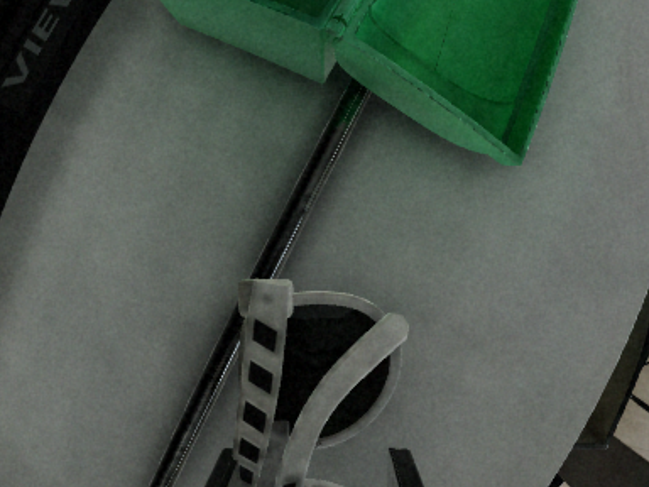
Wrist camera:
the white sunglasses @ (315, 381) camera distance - 12.9cm
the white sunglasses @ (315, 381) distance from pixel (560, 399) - 11.6cm
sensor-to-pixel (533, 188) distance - 17.0cm
